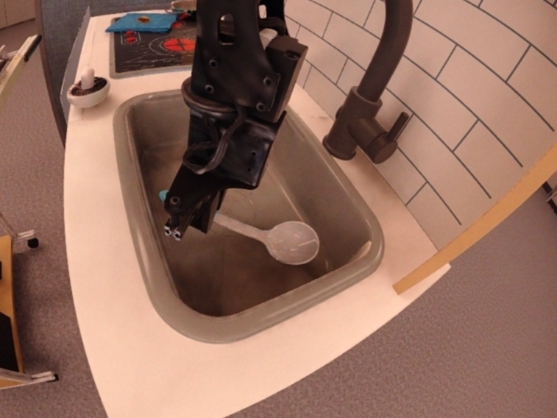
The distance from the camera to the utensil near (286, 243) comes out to 220 mm.
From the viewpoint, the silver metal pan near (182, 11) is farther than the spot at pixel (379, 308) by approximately 196 mm.
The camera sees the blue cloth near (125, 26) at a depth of 331 mm.
